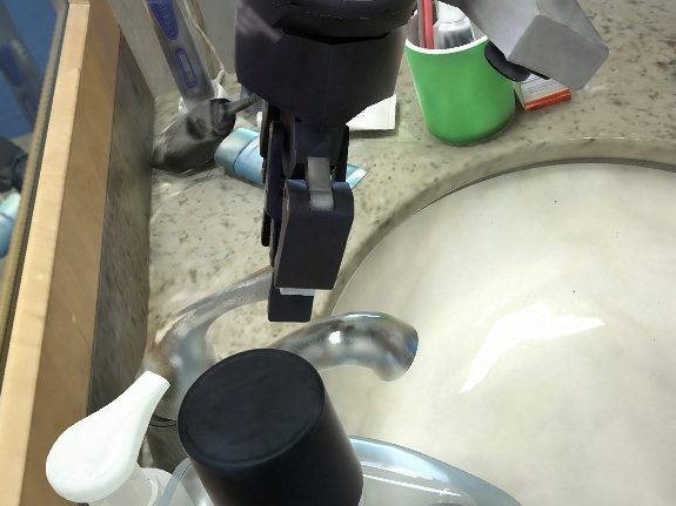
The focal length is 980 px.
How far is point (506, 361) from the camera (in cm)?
74.6
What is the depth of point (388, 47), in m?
0.392
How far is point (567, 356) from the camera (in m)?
0.728
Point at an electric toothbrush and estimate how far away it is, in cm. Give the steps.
Pixel: (161, 15)
Opposite edges: (164, 56), (194, 43)
Size in pixels = sqrt((194 - 164)^2 + (56 - 43)^2) = 33 px
Actual size ≈ 2.7 cm
Depth = focal length * actual size / size in pixels = 980 * 2.7 / 33 = 80.2 cm
